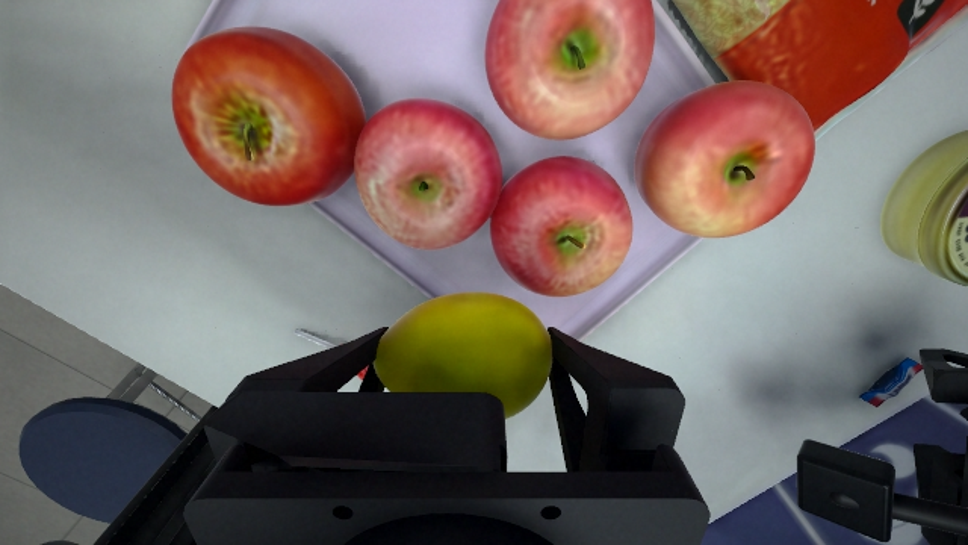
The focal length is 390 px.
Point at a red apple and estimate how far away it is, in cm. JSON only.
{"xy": [279, 97], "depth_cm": 16.7}
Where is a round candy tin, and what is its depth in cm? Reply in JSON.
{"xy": [905, 224], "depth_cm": 25.8}
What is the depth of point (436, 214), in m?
0.198
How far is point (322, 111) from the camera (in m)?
0.175
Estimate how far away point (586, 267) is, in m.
0.212
